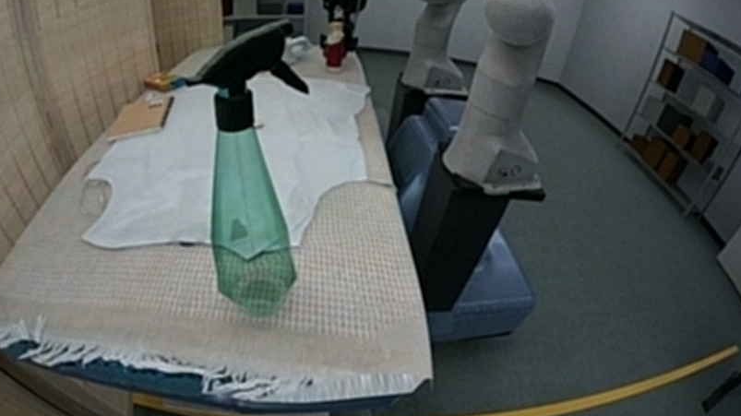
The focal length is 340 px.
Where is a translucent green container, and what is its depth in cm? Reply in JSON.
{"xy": [264, 288], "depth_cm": 33.9}
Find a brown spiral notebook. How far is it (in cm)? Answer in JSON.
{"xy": [130, 124], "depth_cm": 69.3}
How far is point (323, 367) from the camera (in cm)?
35.5
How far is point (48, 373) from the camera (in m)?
0.484
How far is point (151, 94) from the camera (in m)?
0.839
